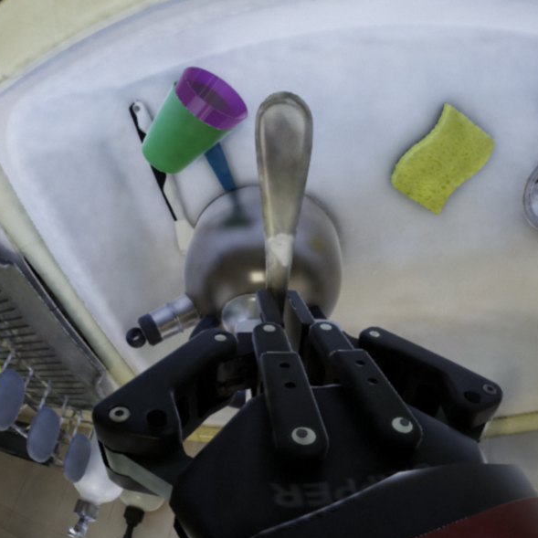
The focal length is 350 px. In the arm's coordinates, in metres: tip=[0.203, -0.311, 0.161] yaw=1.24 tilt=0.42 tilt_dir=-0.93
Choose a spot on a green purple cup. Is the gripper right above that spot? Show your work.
Green purple cup: at (205, 99)
Where the gripper would land: (295, 146)
Gap right in the image ~ -0.101 m
Gap up in the image ~ 0.045 m
Image right, in the arm's axes = (cos(yaw), sin(yaw)) = (cos(1.24), sin(1.24)) = (0.325, 0.946)
Image up, in the arm's axes = (-sin(yaw), cos(yaw)) = (-0.946, 0.325)
Move = gap right * image right + gap up * image up = -0.101 * (0.325, 0.946) + 0.045 * (-0.946, 0.325) = (-0.075, -0.081) m
Goal = tip + move = (0.203, -0.311) + (-0.075, -0.081) = (0.128, -0.392) m
Length of the move = sqrt((-0.075)**2 + (-0.081)**2) = 0.110 m
Lined up (within 0.02 m)? 0.110 >= 0.02, so no
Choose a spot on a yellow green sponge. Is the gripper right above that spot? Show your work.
Yellow green sponge: at (441, 171)
Where the gripper would land: (295, 146)
Gap right in the image ~ 0.163 m
Gap up in the image ~ 0.017 m (measured parallel to the ground, though from here the point appears below the landing spot)
Image right, in the arm's axes = (cos(yaw), sin(yaw)) = (cos(1.24), sin(1.24)) = (0.325, 0.946)
Image up, in the arm's axes = (-sin(yaw), cos(yaw)) = (-0.946, 0.325)
Move = gap right * image right + gap up * image up = 0.163 * (0.325, 0.946) + 0.017 * (-0.946, 0.325) = (0.037, 0.160) m
Goal = tip + move = (0.203, -0.311) + (0.037, 0.160) = (0.240, -0.151) m
Length of the move = sqrt(0.037**2 + 0.160**2) = 0.164 m
Lined up (within 0.02 m)? 0.164 >= 0.02, so no
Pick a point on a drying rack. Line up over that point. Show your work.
Drying rack: at (15, 315)
Where the gripper would land: (295, 146)
Gap right in the image ~ -0.264 m
Gap up in the image ~ -0.132 m
Image right, in the arm's axes = (cos(yaw), sin(yaw)) = (cos(1.24), sin(1.24)) = (0.325, 0.946)
Image up, in the arm's axes = (-sin(yaw), cos(yaw)) = (-0.946, 0.325)
Move = gap right * image right + gap up * image up = -0.264 * (0.325, 0.946) + (-0.132) * (-0.946, 0.325) = (0.039, -0.293) m
Goal = tip + move = (0.203, -0.311) + (0.039, -0.293) = (0.242, -0.604) m
Length of the move = sqrt(0.039**2 + (-0.293)**2) = 0.296 m
Lined up to begin with (within 0.02 m)? 0.296 >= 0.02, so no
